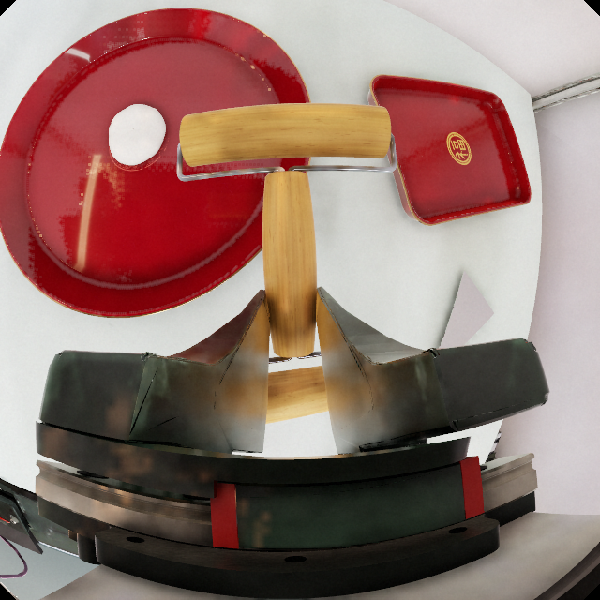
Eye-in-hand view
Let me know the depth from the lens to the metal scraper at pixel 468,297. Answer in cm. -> Approximately 29.0cm
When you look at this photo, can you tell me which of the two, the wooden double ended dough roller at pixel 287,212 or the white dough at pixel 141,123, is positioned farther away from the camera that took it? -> The white dough
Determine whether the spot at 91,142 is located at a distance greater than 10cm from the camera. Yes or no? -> Yes
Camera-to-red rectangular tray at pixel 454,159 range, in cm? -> Approximately 27.1cm
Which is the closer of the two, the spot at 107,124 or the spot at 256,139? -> The spot at 256,139
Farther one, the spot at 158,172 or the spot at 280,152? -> The spot at 158,172
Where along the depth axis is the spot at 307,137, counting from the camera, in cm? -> Approximately 12.0cm
